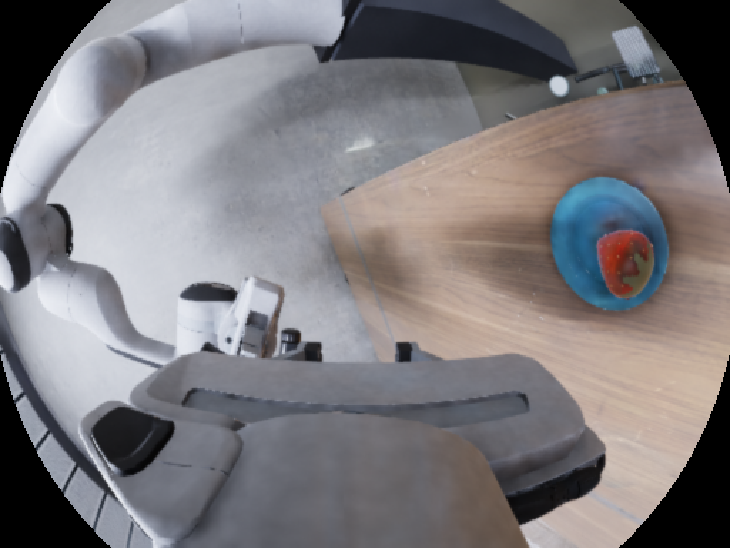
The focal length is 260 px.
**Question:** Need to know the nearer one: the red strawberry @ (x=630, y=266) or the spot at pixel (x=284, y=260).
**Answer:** The red strawberry @ (x=630, y=266)

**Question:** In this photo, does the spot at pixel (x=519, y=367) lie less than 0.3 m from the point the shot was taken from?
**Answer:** Yes

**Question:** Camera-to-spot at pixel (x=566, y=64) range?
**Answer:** 0.426 m

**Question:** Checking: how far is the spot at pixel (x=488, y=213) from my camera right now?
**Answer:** 0.231 m

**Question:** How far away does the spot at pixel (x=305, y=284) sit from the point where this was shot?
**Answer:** 0.807 m

